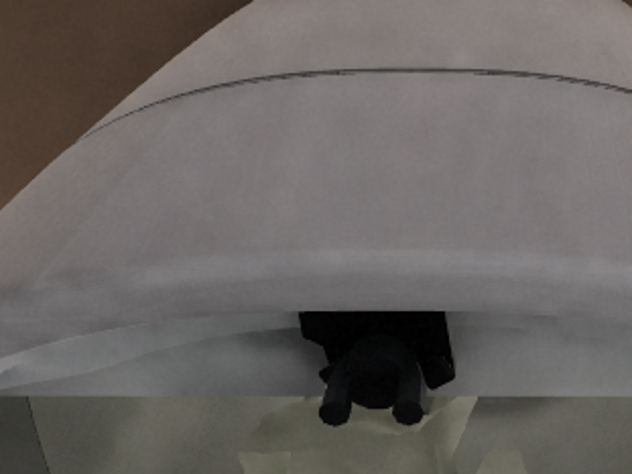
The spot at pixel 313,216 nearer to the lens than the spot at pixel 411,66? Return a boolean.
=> true
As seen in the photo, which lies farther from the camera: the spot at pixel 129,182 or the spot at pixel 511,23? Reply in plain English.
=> Of the spot at pixel 129,182 and the spot at pixel 511,23, the camera is farther from the spot at pixel 511,23.
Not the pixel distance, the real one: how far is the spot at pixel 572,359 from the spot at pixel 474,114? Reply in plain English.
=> The actual distance between the spot at pixel 572,359 and the spot at pixel 474,114 is close to 2.7 centimetres.
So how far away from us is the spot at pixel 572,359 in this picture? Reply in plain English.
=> The spot at pixel 572,359 sits 7.8 centimetres from the camera.
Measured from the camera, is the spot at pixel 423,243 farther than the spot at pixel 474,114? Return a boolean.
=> false
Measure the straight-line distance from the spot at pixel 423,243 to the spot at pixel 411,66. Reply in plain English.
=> The straight-line distance between the spot at pixel 423,243 and the spot at pixel 411,66 is 4.1 centimetres.
